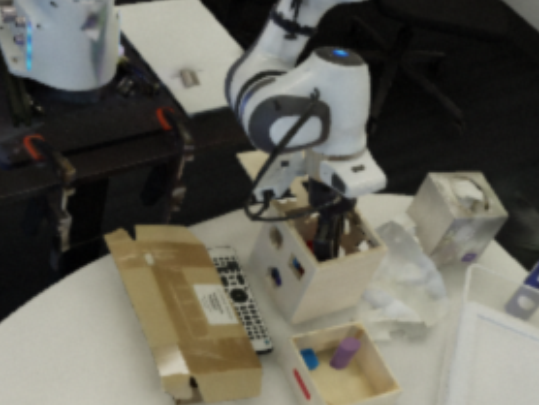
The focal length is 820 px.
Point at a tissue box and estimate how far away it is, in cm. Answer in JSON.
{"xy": [464, 229], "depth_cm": 140.4}
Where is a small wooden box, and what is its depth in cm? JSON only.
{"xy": [363, 396], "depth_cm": 124.1}
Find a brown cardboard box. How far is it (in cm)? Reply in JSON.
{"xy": [210, 332], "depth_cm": 116.2}
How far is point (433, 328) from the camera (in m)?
1.38
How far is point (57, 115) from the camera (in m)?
1.21
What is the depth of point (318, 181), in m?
1.16
